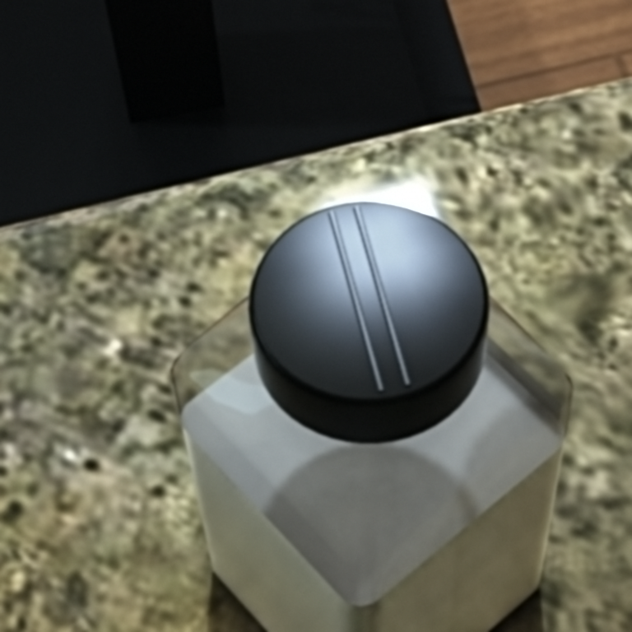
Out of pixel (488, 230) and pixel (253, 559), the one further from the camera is pixel (488, 230).
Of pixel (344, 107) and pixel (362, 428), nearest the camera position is pixel (362, 428).
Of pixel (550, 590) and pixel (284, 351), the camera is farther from pixel (550, 590).
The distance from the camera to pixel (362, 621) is 451 mm.
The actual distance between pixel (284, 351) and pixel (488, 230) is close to 220 mm.
